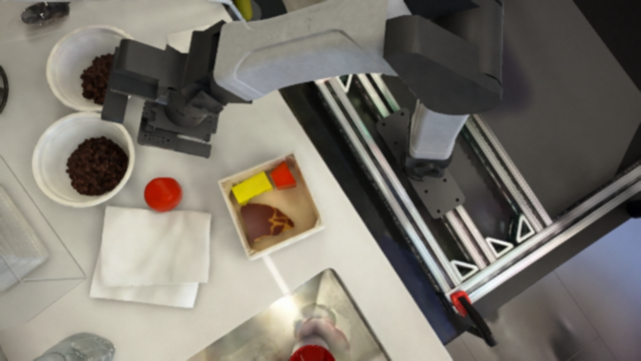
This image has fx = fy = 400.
> Give me the range from the camera to the white bowl at (79, 126). Give it in mm.
about 650 millimetres
> Which is closer to where the photo was taken from, the wooden box at (306, 209) or the clear holder at (45, 279)?
the clear holder
> Which is nearer in depth, the spot at pixel (525, 61) or the yellow toy block at (256, 188)?
the yellow toy block at (256, 188)
> Guess how far the spot at pixel (14, 348) is from the lens. Give it in mm.
about 615 millimetres
> Say the depth of the white towel at (150, 241). Give it in mm.
about 637 millimetres
> For this image, determine the depth of the spot at pixel (399, 284). Give it in mm.
about 666 millimetres
> the depth at the spot at pixel (508, 69), in mm?
about 794 millimetres
> Say the depth of the spot at pixel (159, 26). Give it in mm.
about 729 millimetres
